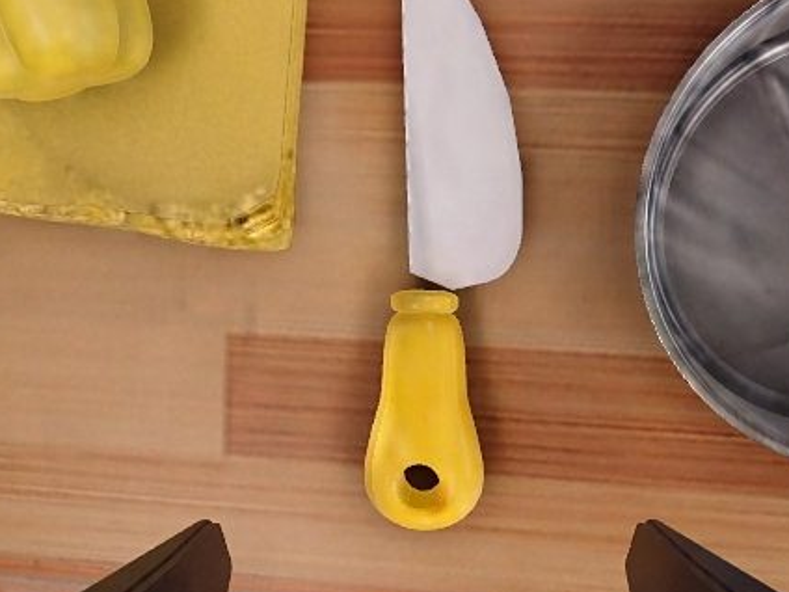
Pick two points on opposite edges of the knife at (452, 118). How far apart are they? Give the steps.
True size ≈ 2.4 cm
Endpoints: (405, 120), (511, 116)
Size in the image = √((511 - 405)² + (120 - 116)²) = 106 px
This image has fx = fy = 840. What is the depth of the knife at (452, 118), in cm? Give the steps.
Depth = focal length · true size / size in the image = 840 · 2.4 / 106 = 19.0 cm
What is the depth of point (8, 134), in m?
0.202
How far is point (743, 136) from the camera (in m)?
0.188
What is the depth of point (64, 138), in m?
0.203
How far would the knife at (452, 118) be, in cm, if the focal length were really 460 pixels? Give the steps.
Depth = focal length · true size / size in the image = 460 · 2.4 / 106 = 10.4 cm
